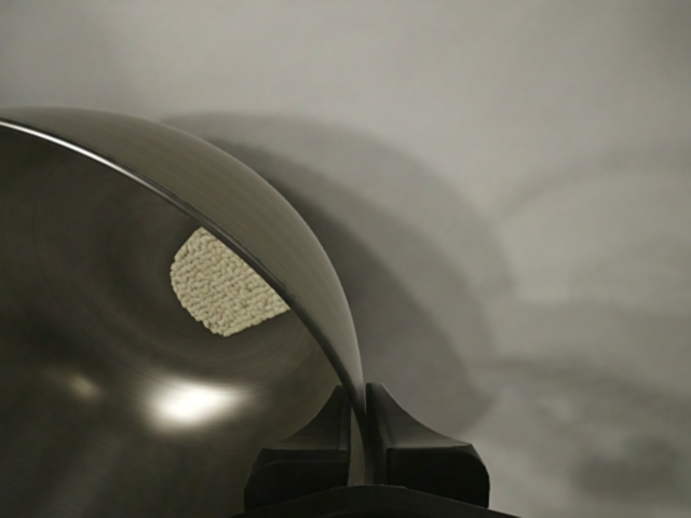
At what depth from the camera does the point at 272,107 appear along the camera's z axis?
215 mm

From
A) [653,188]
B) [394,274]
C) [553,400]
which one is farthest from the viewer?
[553,400]

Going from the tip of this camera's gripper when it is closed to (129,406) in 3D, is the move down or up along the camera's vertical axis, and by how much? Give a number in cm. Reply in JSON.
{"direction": "down", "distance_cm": 2.5}

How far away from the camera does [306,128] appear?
21.7 centimetres

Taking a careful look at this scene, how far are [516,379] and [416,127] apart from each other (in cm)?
14.0

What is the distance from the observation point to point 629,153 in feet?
0.654

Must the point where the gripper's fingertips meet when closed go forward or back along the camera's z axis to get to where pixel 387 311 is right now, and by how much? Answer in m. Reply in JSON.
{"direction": "forward", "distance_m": 0.063}

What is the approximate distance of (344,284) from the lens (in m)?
0.253

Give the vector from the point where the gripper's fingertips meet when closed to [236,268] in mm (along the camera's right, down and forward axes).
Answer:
(-50, -53, 26)

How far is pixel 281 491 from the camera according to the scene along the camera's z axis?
0.391 ft

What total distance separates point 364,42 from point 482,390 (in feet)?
0.593

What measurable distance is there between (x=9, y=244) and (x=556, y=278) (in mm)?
255

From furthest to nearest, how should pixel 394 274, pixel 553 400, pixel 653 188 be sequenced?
pixel 553 400, pixel 394 274, pixel 653 188

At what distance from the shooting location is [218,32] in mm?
203

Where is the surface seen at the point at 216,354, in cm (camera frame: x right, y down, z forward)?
(-7.0, 5.2, 27.9)

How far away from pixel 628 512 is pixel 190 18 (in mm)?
342

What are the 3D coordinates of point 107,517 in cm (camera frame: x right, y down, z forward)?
(-11.7, 12.7, 25.4)

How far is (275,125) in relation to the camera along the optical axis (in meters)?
0.218

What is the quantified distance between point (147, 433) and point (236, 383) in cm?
5.6

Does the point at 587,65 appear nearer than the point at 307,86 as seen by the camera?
Yes

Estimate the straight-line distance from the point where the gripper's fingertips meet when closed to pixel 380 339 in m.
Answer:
0.075

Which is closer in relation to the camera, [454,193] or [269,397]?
[454,193]

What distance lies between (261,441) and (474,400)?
11.4 centimetres

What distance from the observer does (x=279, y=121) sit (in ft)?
0.713

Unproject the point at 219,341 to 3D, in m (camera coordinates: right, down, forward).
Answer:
(-0.067, 0.044, 0.273)

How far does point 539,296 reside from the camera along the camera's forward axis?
237 millimetres

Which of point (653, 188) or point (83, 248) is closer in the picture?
point (653, 188)
